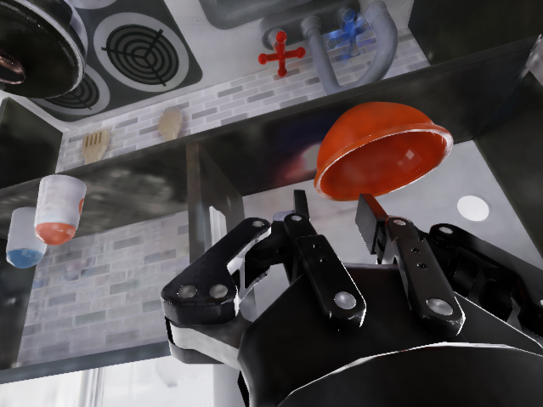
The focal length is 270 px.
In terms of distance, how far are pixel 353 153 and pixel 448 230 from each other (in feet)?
0.53

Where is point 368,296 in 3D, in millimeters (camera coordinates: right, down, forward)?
(31, 29, 84)

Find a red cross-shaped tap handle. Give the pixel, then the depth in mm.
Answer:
(282,54), 331 mm

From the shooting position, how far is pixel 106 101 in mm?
424

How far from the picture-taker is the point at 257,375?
0.06 meters

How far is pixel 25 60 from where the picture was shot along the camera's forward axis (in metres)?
0.27

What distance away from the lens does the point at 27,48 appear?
0.26m

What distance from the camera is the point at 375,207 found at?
0.15 meters

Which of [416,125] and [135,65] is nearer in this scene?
[416,125]

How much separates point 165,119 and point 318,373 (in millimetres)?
427

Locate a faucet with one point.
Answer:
(386, 47)

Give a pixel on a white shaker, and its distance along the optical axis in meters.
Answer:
(69, 200), 0.237 meters

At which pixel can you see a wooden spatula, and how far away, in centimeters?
(97, 143), 42.4 centimeters

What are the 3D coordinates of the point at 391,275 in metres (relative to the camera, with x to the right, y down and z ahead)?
(0.042, 0.025, 0.094)

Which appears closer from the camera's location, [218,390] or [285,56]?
[218,390]

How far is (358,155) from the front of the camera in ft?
0.88

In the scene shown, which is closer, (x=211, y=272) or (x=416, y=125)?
(x=211, y=272)

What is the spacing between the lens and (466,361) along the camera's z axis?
0.123ft

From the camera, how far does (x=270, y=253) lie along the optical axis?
0.412ft

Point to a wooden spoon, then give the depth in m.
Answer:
(172, 116), 0.411 m

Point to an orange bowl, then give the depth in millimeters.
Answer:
[360,154], 268 millimeters

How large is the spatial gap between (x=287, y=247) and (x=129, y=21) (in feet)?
1.19

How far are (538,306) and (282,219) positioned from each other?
0.10m
